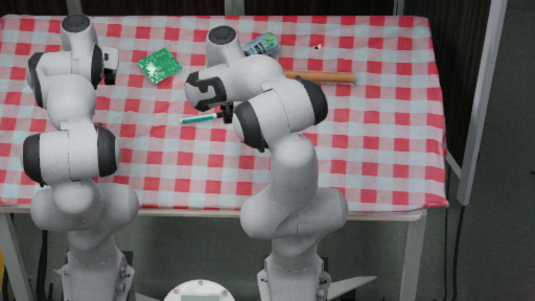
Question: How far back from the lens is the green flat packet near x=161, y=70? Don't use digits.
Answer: fifteen feet

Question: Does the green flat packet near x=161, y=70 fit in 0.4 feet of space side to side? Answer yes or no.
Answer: yes

